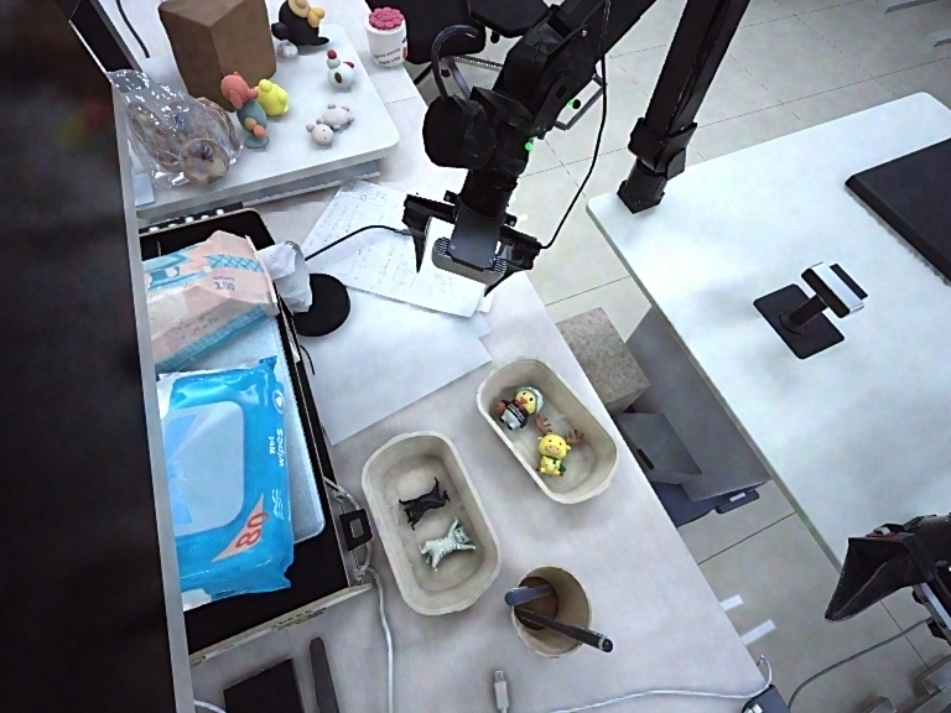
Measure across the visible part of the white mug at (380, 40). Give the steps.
Actual size ~ 7.7 cm
Edges: (366, 40), (405, 40)
Apparent size = 405 - 366 = 39 px
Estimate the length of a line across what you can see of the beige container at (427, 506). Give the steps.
Actual size ~ 19.4 cm
Edges: (400, 434), (465, 607)
Apparent size = sqrt((465 - 400)**2 + (607 - 434)**2) = 185 px
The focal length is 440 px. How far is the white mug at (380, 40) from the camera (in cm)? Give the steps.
Distance from the camera = focal length * actual size / apparent size = 440 * 7.7 / 39 = 86.9 cm
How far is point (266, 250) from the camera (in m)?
0.550
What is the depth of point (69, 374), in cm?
24.1
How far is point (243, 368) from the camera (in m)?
0.435
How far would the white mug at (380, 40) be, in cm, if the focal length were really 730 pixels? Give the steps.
Distance from the camera = focal length * actual size / apparent size = 730 * 7.7 / 39 = 144.1 cm
